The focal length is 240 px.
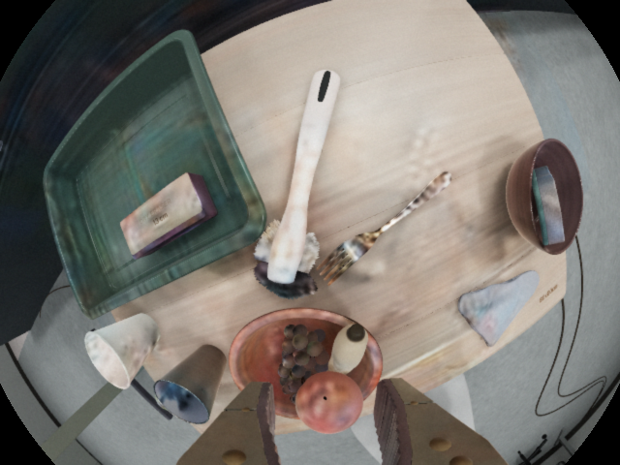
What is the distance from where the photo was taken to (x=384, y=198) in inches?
10.10

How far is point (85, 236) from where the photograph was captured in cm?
27.1

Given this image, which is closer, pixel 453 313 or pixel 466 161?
pixel 466 161

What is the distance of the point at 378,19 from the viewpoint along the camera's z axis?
22.2cm

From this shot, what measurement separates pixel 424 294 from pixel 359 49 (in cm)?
31.9

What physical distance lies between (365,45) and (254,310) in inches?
14.50

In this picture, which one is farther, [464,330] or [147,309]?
[147,309]

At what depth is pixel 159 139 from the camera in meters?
0.255

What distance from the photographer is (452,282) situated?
10.43 inches

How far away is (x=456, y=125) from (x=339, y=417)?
34.9cm

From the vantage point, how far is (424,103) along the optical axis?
237mm

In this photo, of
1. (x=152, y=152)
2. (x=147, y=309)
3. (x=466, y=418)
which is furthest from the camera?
(x=466, y=418)

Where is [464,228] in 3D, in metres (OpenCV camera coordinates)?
(0.194, -0.005, 0.255)

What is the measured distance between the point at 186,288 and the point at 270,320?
5.89 inches

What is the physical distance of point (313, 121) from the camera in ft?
0.737

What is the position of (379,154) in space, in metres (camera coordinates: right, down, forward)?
(0.078, -0.088, 0.250)

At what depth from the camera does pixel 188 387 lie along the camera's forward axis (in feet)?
0.630
